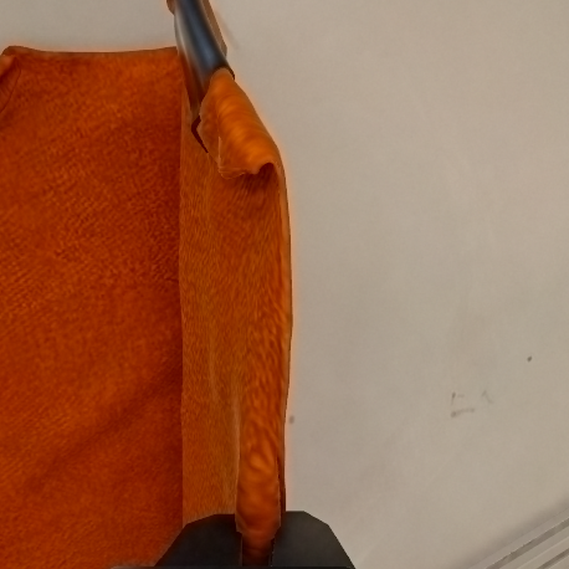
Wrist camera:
Find the distance between the spot at pixel (420,405) and the camera. (in centimetres) Leave out the unit. Answer: 32.2
depth check: the spot at pixel (547,9) vs the spot at pixel (142,41), which is farther Answer: spot at pixel (547,9)
What is the Euclidean distance between the spot at pixel (142,41) and the spot at pixel (388,61) (centimetres)? Leave out the unit. Answer: 12.0
Can you see whether the spot at pixel (472,369) or the spot at pixel (213,451) is farther from the camera? Answer: spot at pixel (472,369)
How far is the spot at pixel (388,61) from me, looking through this camera (centimetres)? Leave out the unit. Answer: 29.2
